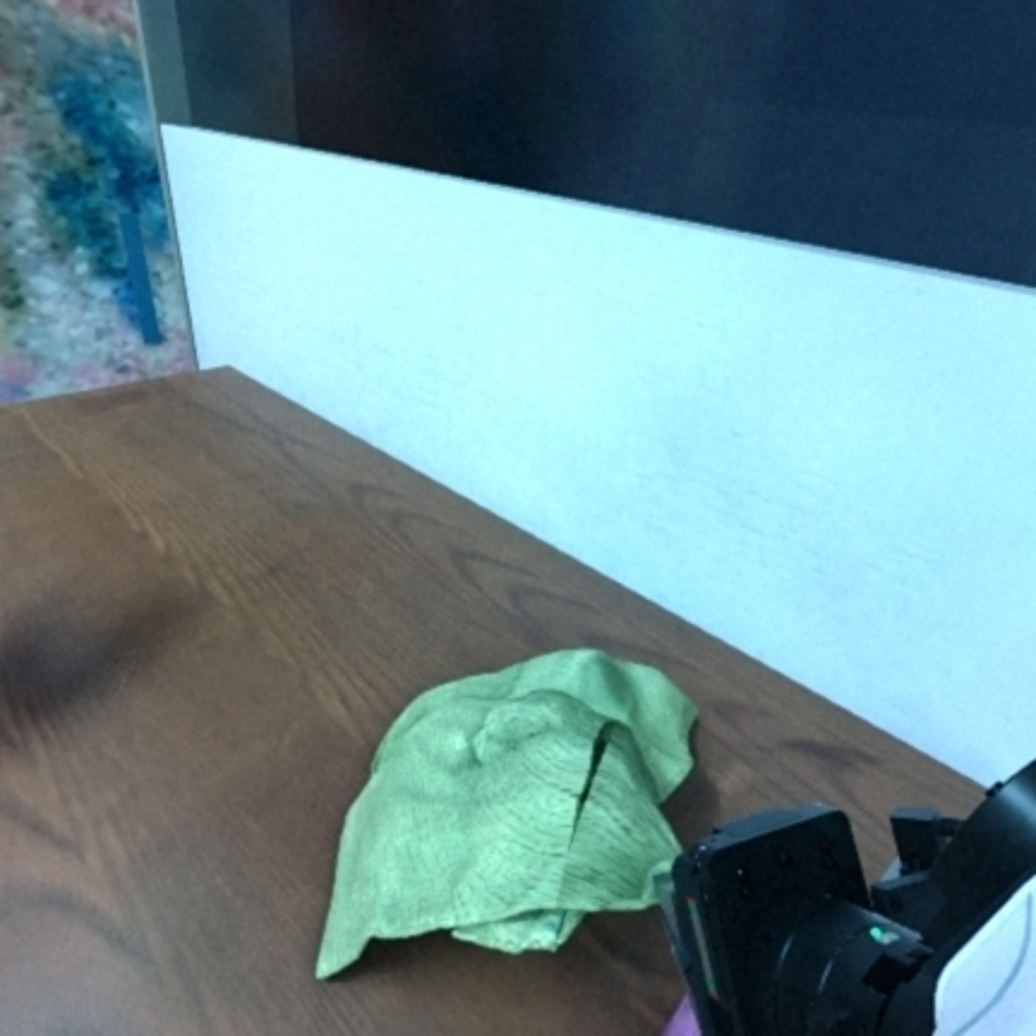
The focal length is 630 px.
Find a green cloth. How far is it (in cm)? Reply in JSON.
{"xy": [502, 754], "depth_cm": 37.8}
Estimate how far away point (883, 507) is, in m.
0.52
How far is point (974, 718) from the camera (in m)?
0.53
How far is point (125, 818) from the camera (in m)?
0.43
